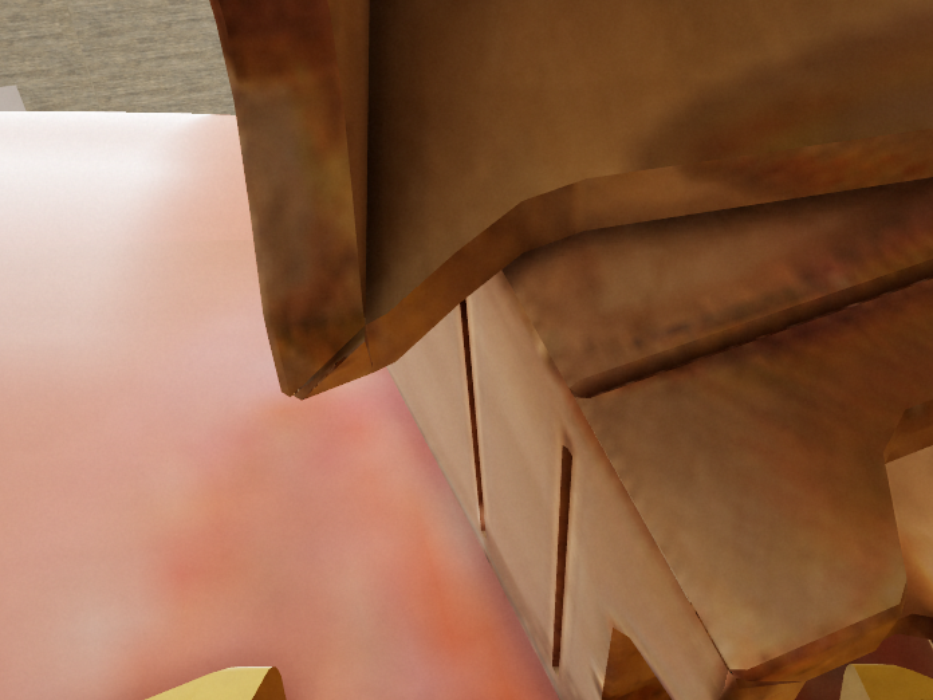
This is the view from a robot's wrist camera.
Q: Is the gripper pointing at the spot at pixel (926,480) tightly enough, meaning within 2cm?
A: No
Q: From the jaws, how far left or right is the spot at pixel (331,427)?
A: Left by 3.1cm
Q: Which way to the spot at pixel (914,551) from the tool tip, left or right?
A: Right
